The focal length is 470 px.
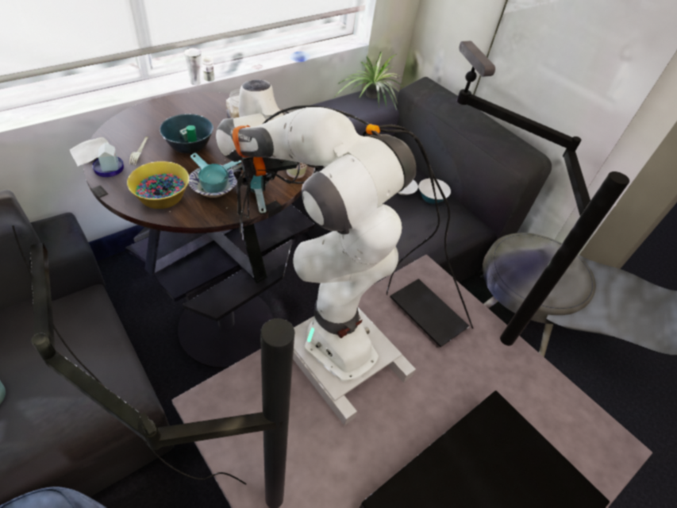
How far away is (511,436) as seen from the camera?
1.208 m

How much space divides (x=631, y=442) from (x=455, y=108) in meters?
1.812

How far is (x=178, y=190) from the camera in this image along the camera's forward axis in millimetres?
1392

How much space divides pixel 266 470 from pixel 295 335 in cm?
48.3

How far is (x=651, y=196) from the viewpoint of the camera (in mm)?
2152

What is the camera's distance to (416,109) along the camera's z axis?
8.765 feet

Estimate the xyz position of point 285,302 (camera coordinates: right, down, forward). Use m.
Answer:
(-0.287, 0.262, 2.531)

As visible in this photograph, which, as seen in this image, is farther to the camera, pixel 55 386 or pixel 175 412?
pixel 175 412

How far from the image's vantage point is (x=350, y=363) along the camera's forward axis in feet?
4.207

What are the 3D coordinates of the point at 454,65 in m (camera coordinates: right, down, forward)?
(0.661, -1.080, 2.740)

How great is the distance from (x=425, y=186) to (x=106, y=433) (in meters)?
1.955

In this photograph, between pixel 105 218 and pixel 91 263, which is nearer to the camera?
pixel 91 263

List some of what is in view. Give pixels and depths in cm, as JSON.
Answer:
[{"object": "yellow bowl", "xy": [146, 171], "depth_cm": 141.7}, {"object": "dark blue bowl", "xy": [201, 131], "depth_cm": 163.5}, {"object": "teal utensil", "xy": [210, 175], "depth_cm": 146.4}, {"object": "green plant", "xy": [371, 92], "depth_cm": 279.8}]

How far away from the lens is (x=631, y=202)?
2235mm

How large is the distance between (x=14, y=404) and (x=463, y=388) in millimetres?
1545

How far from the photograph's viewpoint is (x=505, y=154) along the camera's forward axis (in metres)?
2.361

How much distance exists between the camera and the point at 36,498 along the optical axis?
1405mm
